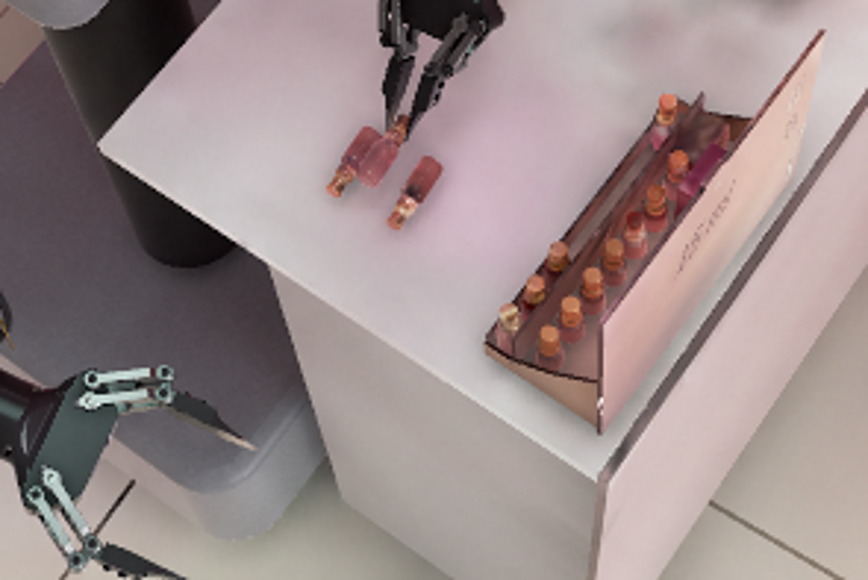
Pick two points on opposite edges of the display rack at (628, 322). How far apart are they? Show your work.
Physical span ≈ 10.4 cm
Edges: (618, 164), (736, 252)
Apparent span = sqrt((736 - 618)^2 + (252 - 164)^2) = 147 px
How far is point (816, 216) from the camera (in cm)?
139.6
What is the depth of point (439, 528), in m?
1.779
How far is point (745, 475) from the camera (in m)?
1.964
